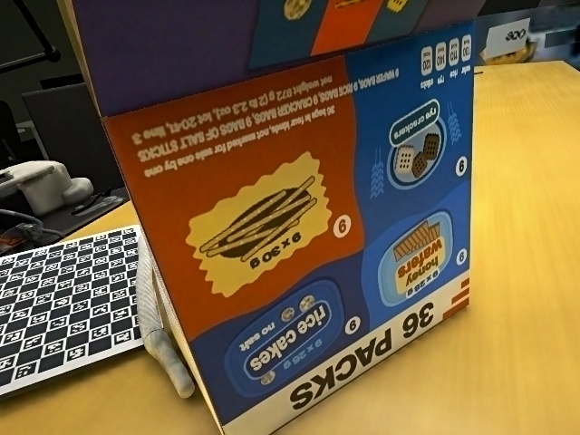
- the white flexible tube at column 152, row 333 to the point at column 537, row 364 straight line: 31 cm.
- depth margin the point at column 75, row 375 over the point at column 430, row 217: 6 cm.
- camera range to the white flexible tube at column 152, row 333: 33 cm.
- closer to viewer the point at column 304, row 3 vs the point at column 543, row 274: The point at column 304, row 3.
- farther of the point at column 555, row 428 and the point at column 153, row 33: The point at column 555, row 428.
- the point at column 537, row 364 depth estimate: 28 cm.
